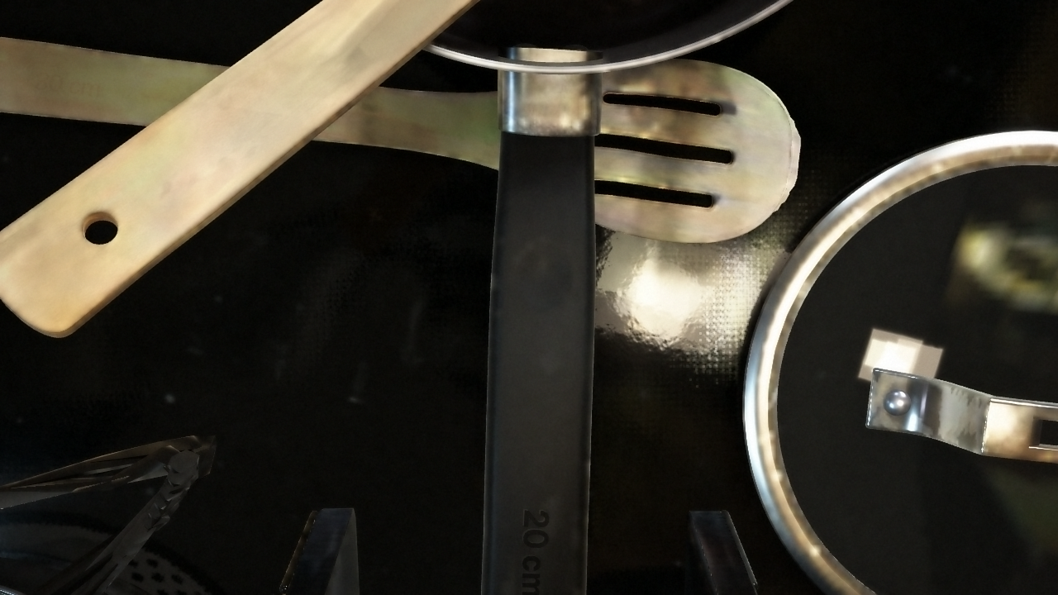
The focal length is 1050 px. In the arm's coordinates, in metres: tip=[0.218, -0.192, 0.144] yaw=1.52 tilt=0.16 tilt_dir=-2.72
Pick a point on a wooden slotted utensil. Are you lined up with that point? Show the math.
Wooden slotted utensil: at (763, 178)
Spot straight below the gripper: (551, 425)
Gap right in the image ≈ 0.066 m
Gap up in the image ≈ 0.068 m
Image right, in the arm's axes = (cos(yaw), sin(yaw)) = (cos(1.52), sin(1.52)) = (0.051, 0.999)
Image up, in the arm's axes = (-sin(yaw), cos(yaw)) = (-0.999, 0.051)
Move = gap right × image right + gap up × image up = 0.066 × (0.051, 0.999) + 0.068 × (-0.999, 0.051) = (-0.065, 0.069) m
New position = tip + move = (0.218, -0.192) + (-0.065, 0.069) = (0.153, -0.123) m
Length of the move = √((-0.065)² + 0.069²) = 0.095 m
Lined up (within 0.02 m)? 0.095 ≥ 0.02, so no
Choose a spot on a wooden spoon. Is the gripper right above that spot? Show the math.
Wooden spoon: at (131, 182)
Spot straight below the gripper: (551, 425)
Gap right in the image ≈ -0.087 m
Gap up in the image ≈ 0.067 m
Image right, in the arm's axes = (cos(yaw), sin(yaw)) = (cos(1.52), sin(1.52)) = (0.051, 0.999)
Image up, in the arm's axes = (-sin(yaw), cos(yaw)) = (-0.999, 0.051)
Move = gap right × image right + gap up × image up = -0.087 × (0.051, 0.999) + 0.067 × (-0.999, 0.051) = (-0.071, -0.083) m
New position = tip + move = (0.218, -0.192) + (-0.071, -0.083) = (0.147, -0.275) m
Length of the move = √((-0.071)² + (-0.083)²) = 0.109 m
Lined up (within 0.02 m)? 0.109 ≥ 0.02, so no
